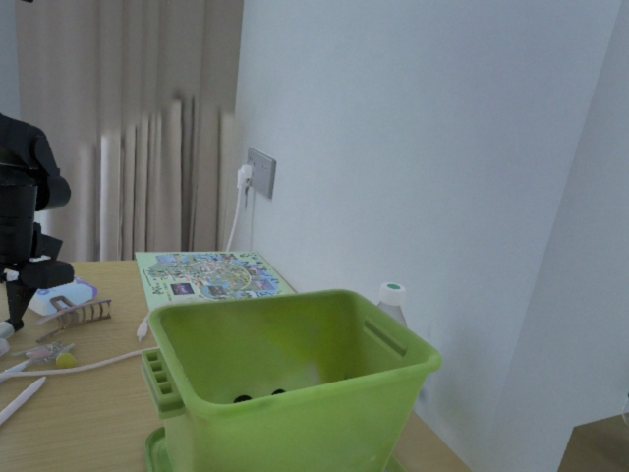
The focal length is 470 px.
Operator: Can you tell how far the pale pink pen at (x=28, y=393) is from the camera?
Robot: about 0.562 m
Operator: Can you tell how far the brown hair clip at (x=63, y=316) is from the camera?
Robot: about 0.722 m
Operator: Can you tell how far the spot at (x=174, y=337) is from the camera?
Robot: about 0.498 m
Operator: Can you tell how far the pink charging cable at (x=71, y=371) is from the camera?
Robot: about 0.623 m
Operator: Can you tell how far the green bin at (x=368, y=384) is from the camera?
Robot: about 0.421 m
Operator: Can you tell how far the spot at (x=402, y=339) is from the camera?
Robot: about 0.524 m
Operator: Estimate how far from the lens the spot at (x=310, y=366) is.
Robot: about 0.605 m
Operator: Give me the range from the camera to the spot at (x=329, y=391).
Robot: about 0.399 m
